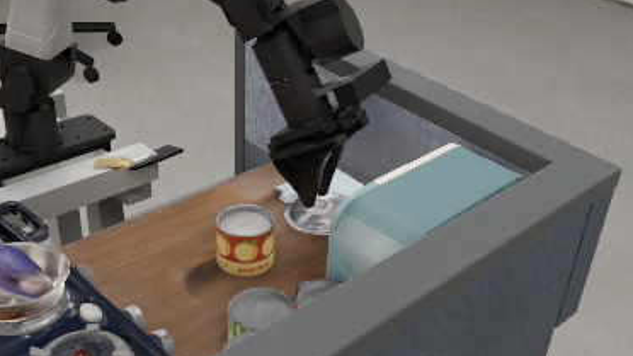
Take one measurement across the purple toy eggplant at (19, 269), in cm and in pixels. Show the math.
True span ≈ 3.7 cm
Endpoints: (0, 289), (30, 259)
Span in pixels = √((30 - 0)² + (289 - 259)²) = 42 px
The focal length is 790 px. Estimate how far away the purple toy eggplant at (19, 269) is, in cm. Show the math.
Depth = focal length · true span / span in pixels = 790 · 3.7 / 42 = 69.6 cm
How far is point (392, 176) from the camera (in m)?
0.80
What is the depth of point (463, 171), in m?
0.82
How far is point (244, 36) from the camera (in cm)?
86.4
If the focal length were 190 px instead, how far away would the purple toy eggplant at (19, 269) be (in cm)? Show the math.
Depth = focal length · true span / span in pixels = 190 · 3.7 / 42 = 16.7 cm
